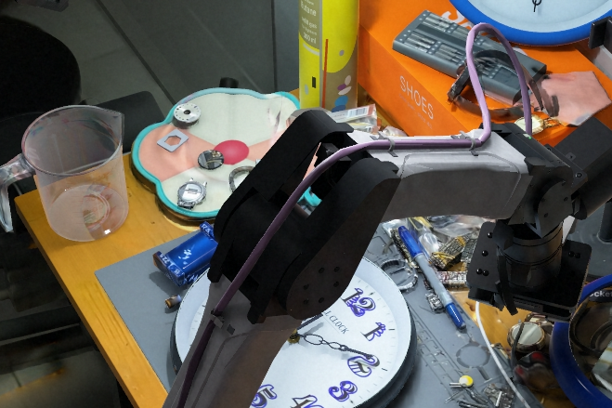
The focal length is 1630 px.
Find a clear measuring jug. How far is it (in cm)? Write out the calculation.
Location: (82, 204)
Endpoints: (55, 108), (62, 236)
Apparent span = √((62 − 55)² + (236 − 108)²) = 128 px
True span ≈ 13.5 cm
Depth = focal length × true span / apparent span = 1630 × 13.5 / 128 = 171.9 cm
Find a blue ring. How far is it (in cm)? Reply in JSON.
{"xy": [568, 378], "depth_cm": 151.4}
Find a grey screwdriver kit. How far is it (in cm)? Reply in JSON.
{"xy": [423, 44], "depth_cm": 173.2}
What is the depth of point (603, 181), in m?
1.39
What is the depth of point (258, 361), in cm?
122.1
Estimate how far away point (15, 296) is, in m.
2.38
